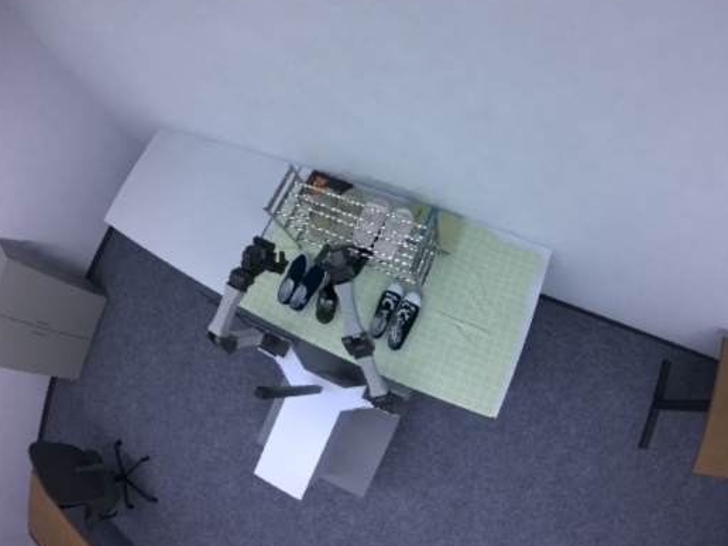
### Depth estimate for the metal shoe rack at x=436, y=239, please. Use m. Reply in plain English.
I'd estimate 1.43 m.

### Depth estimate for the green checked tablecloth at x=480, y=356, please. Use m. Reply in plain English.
I'd estimate 1.43 m.

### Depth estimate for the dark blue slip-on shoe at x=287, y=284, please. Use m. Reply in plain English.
I'd estimate 1.67 m.

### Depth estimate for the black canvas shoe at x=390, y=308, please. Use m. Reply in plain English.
I'd estimate 1.48 m.

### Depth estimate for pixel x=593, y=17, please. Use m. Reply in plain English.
I'd estimate 0.47 m.

